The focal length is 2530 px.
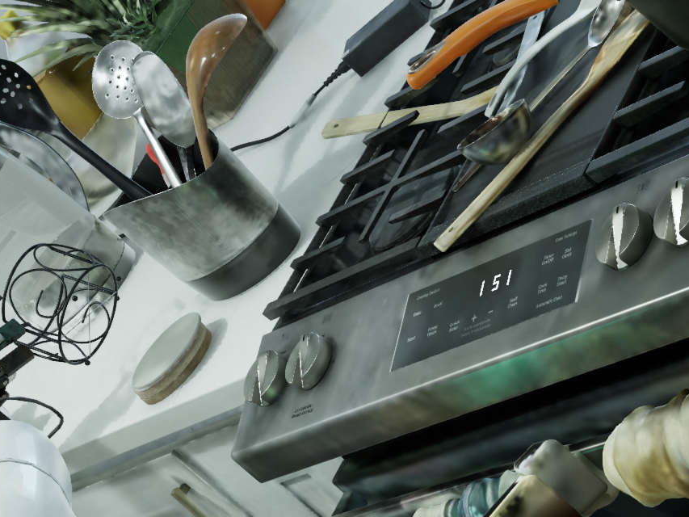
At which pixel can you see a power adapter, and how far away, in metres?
[363,51], 2.872 metres

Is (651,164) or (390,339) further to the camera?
(390,339)

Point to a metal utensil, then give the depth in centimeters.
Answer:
[489,137], 222.0 centimeters

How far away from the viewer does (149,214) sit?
2618 mm

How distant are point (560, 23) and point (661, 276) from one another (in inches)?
20.23

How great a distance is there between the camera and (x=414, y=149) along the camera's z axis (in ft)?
8.123

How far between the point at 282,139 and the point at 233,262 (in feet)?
1.191

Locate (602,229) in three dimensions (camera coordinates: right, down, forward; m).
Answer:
(0.208, -0.024, 2.033)

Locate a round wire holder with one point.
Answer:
[74, 363]

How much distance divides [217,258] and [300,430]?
351 mm

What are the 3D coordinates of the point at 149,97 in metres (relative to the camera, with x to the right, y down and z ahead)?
(-0.207, -0.170, 2.671)

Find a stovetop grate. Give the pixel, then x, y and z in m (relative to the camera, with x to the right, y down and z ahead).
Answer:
[331, 218], at (-0.013, -0.040, 2.532)

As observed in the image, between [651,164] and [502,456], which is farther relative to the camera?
[502,456]

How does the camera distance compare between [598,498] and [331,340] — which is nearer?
[598,498]

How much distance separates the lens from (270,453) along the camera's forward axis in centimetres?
238.7

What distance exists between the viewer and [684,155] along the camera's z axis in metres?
2.029

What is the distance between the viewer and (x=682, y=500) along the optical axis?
223.7 centimetres

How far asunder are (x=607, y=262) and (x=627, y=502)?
0.348 m

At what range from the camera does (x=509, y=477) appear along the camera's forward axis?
2.215 m

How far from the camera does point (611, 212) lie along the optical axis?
2.062 meters

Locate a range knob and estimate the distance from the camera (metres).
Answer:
(682, 216), 1.941 metres

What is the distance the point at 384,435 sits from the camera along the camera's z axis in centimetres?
227.4
